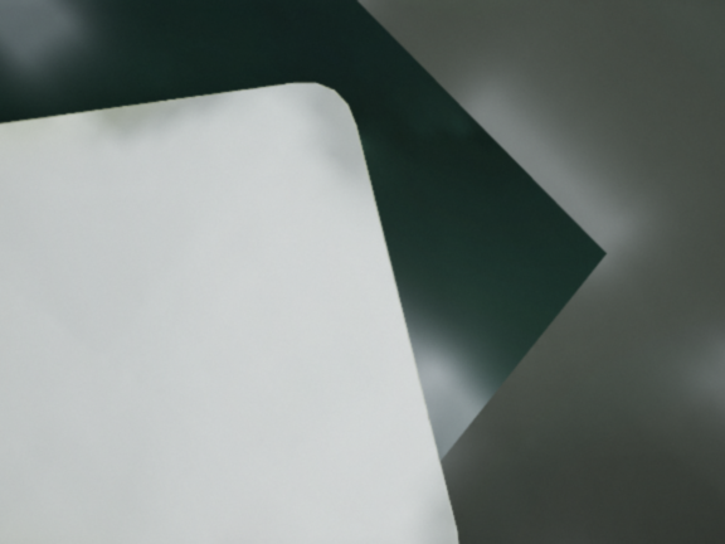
Question: Quick one: depth of point 451,210?
Options: 23.4cm | 6.9cm | 12.7cm | 43.3cm
Answer: 23.4cm

Question: Of point 429,372 and point 193,321, which lies nearer to the camera?
Options: point 193,321 | point 429,372
Answer: point 193,321

Question: What's the camera's distance to point 603,179?
Options: 63.7cm | 112.1cm
Answer: 112.1cm

Question: In three-dimensional space, how far apart are point 603,179 and point 451,210?
Options: 246.3cm | 98.8cm | 156.0cm | 388.9cm
Answer: 98.8cm

Question: At what distance from the camera does point 64,479 appear?
Options: 16.8cm | 34.2cm | 4.0cm | 8.2cm
Answer: 16.8cm

